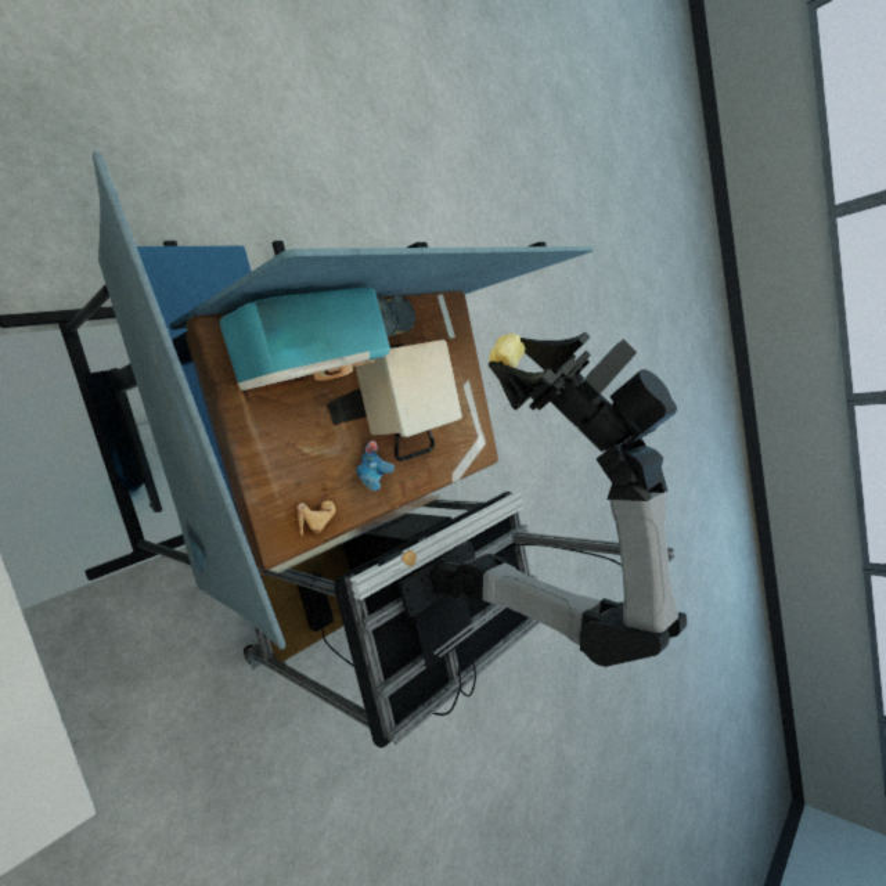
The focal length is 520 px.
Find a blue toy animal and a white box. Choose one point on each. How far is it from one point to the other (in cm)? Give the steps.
Blue toy animal: pixel (368, 471), depth ≈ 90.3 cm
White box: pixel (407, 404), depth ≈ 89.4 cm
Difference in the image plane ≈ 13.2 cm
Depth difference = 90.3 − 89.4 = 0.9 cm
Distance = √(difference in the image plane² + depth difference²) = √(13.2² + 0.9²) = 13.2 cm
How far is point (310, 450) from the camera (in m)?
0.876
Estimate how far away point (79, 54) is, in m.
1.232
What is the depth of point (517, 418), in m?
2.323
